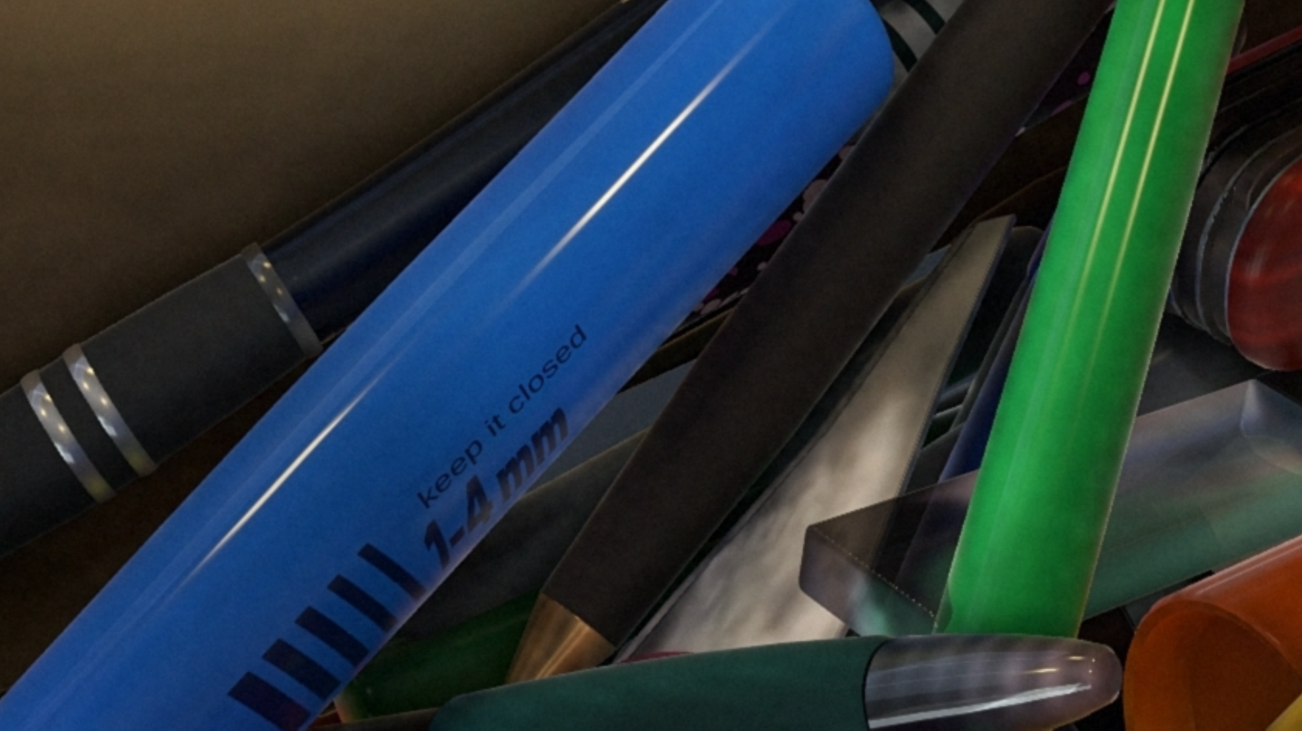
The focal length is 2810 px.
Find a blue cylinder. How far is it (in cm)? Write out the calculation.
Pixel: (334, 576)
Edge pixels: (365, 311), (541, 473)
Size in the image = sqrt((541 - 365)^2 + (473 - 311)^2) = 239 px
True size: about 1.7 cm
Distance from the camera = focal length * true size / size in the image = 2810 * 1.7 / 239 = 20.0 cm
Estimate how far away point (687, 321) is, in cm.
22.9
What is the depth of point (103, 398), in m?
0.228
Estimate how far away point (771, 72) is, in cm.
21.5
